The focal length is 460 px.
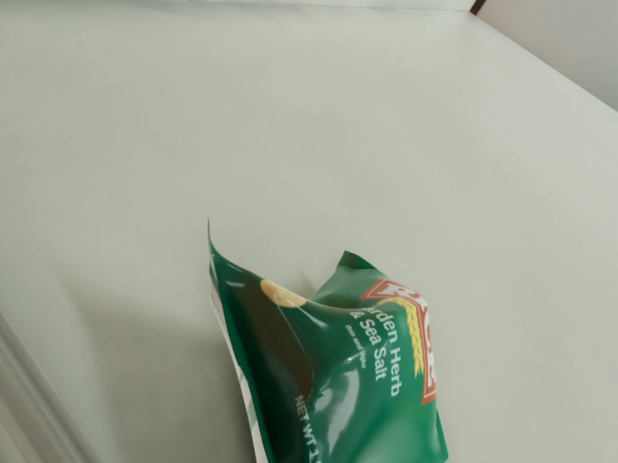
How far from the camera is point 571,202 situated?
0.557 m

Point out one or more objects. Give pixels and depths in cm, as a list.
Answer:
- green chip bag (373,400): 17.3 cm

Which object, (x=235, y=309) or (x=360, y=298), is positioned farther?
(x=360, y=298)

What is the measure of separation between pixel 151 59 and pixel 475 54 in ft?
2.151

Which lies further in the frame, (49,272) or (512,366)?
(512,366)

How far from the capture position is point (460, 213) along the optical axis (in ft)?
1.426

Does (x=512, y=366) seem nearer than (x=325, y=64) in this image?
Yes

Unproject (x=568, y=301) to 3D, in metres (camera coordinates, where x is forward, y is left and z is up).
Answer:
(0.404, -0.225, -0.061)

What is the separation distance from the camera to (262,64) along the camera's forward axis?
1.584 ft

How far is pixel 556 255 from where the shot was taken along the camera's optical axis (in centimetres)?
45.3

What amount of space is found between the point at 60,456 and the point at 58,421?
1.4cm

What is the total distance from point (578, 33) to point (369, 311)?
1.159 m

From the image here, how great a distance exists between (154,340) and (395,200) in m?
0.245

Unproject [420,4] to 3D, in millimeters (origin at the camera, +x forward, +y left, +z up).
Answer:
(911, -219, 445)

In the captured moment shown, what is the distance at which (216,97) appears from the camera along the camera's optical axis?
0.404 m

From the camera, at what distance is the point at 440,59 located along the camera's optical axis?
2.444ft

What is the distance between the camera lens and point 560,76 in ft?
3.319

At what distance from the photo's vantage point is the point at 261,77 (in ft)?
1.517
